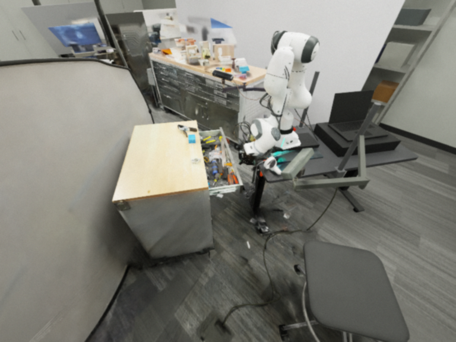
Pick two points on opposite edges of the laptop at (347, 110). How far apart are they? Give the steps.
Physical size ≈ 37.3 cm
Opposite edges: (340, 136), (354, 91)
Size in pixels = sqrt((354 - 340)^2 + (136 - 91)^2) = 47 px
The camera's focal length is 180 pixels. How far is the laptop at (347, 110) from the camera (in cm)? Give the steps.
Depth = focal length * physical size / size in pixels = 180 * 37.3 / 47 = 142.9 cm
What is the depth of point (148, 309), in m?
1.277
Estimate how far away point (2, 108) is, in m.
0.651
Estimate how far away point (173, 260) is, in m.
1.511
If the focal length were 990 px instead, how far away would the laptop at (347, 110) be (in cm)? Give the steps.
Depth = focal length * physical size / size in pixels = 990 * 37.3 / 47 = 785.7 cm
